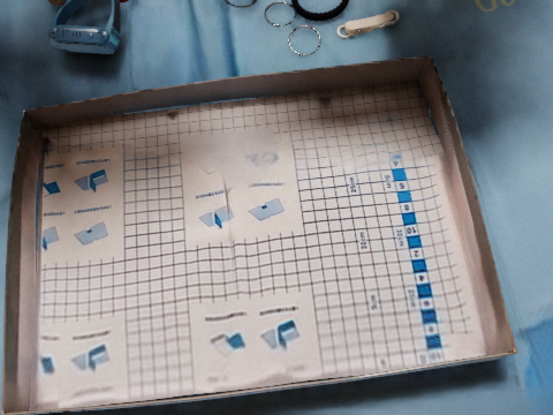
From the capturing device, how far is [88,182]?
1.441 feet

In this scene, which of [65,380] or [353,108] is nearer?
[65,380]

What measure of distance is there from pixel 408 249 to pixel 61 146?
0.308 m

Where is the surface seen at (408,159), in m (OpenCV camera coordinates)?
(0.110, -0.040, 0.433)

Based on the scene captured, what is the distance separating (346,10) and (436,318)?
289 millimetres

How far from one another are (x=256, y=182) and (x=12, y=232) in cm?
19.5

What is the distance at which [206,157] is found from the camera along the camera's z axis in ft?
1.450

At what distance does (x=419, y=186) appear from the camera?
423mm

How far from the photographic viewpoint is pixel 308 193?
424mm

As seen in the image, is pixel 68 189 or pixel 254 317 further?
pixel 68 189

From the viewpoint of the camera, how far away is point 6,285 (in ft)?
1.248

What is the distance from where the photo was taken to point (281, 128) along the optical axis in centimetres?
45.3

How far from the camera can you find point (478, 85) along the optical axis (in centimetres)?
45.3

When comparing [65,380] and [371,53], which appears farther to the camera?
[371,53]

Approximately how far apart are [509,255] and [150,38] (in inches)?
14.27

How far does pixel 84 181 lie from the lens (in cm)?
44.0

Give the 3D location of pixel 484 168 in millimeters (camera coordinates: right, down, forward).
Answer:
(172, -32, 430)
